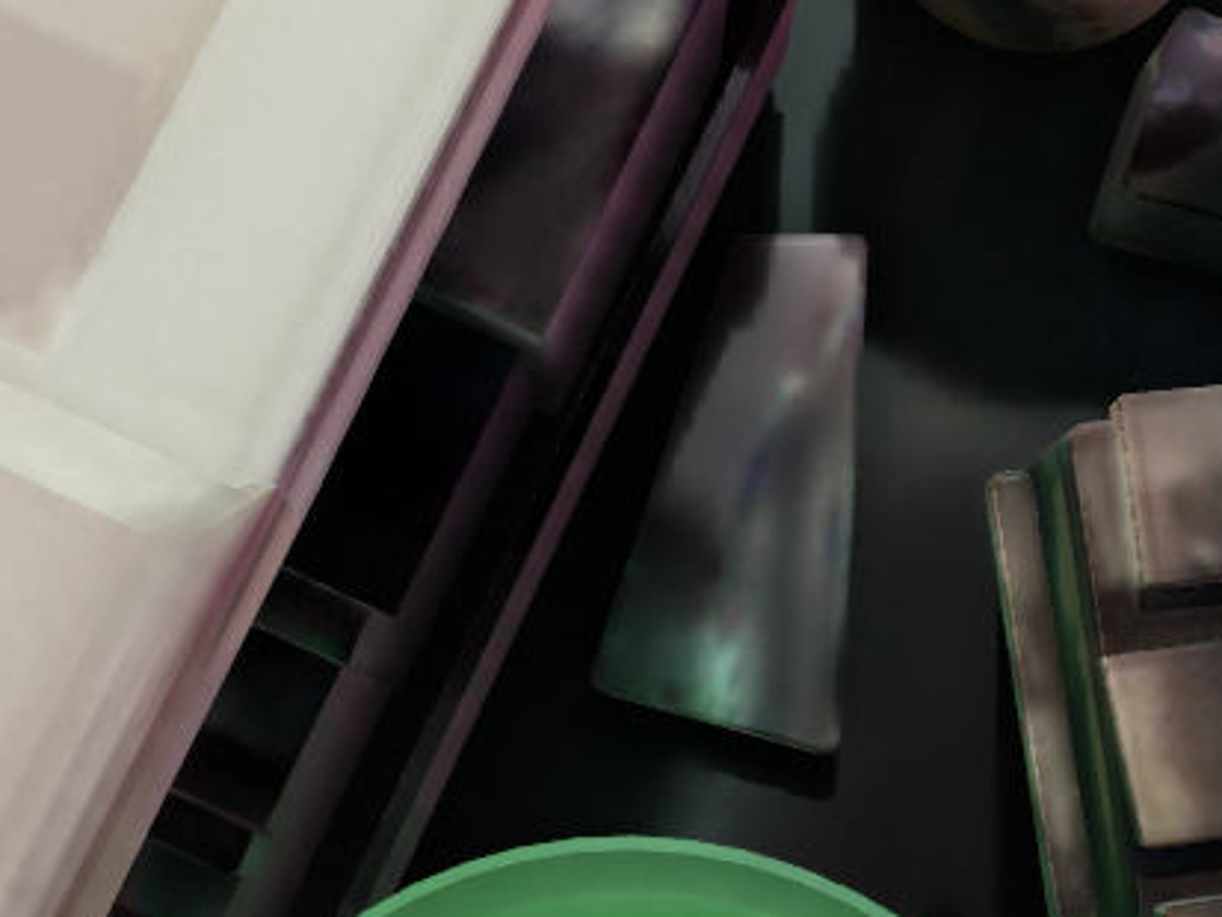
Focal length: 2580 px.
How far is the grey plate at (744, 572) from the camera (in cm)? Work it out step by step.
Physical size ≈ 6.4 cm
Edge pixels: (715, 724), (743, 234)
Size in the image = sqrt((743 - 715)^2 + (724 - 234)^2) = 491 px
Depth = focal length * physical size / size in the image = 2580 * 6.4 / 491 = 33.6 cm
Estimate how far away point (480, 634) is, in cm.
29.4
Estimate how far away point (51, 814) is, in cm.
18.3
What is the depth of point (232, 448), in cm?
19.3
